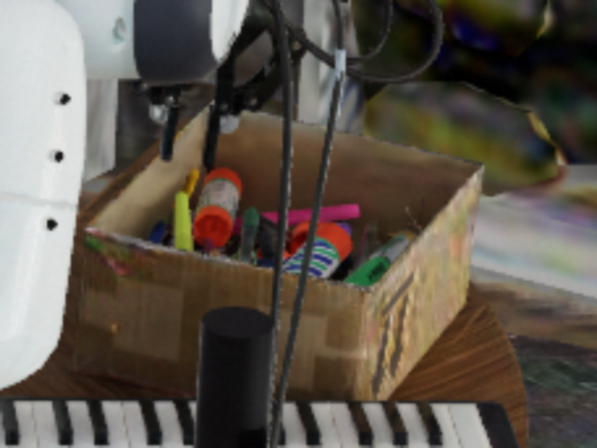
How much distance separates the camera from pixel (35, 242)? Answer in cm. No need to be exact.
211
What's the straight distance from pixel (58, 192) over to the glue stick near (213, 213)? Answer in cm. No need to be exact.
70
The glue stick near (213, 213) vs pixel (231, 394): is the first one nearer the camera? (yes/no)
No
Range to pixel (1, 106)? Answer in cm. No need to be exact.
209
